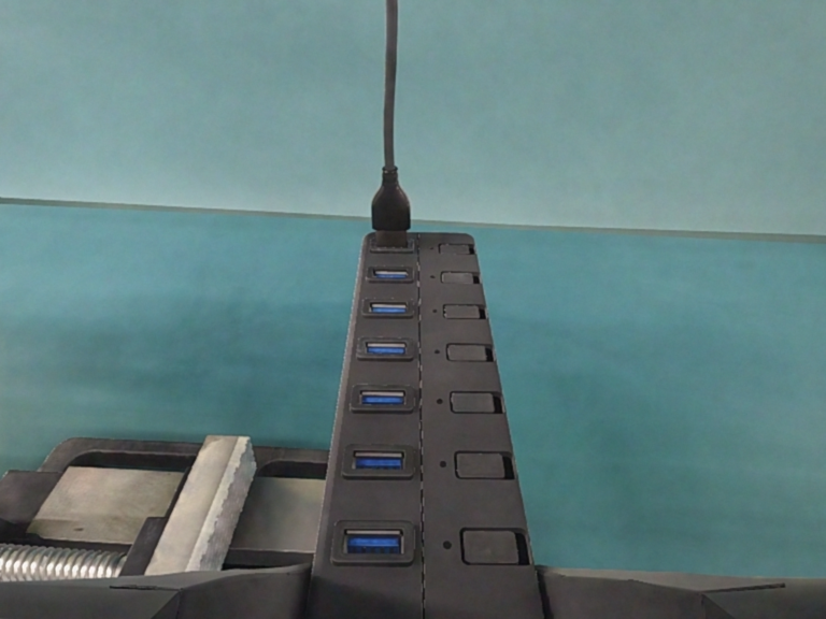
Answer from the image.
In the tool frame, the dark grey usb cable at (x=389, y=47) is offset from the fingertips by 9 millimetres to the left, 146 millimetres up and 31 millimetres forward.
Getting the TCP in line with the black usb plug takes 8 millimetres to the left and 106 millimetres up.
Looking down the gripper's axis, the fingertips are behind the black usb plug by 68 millimetres.
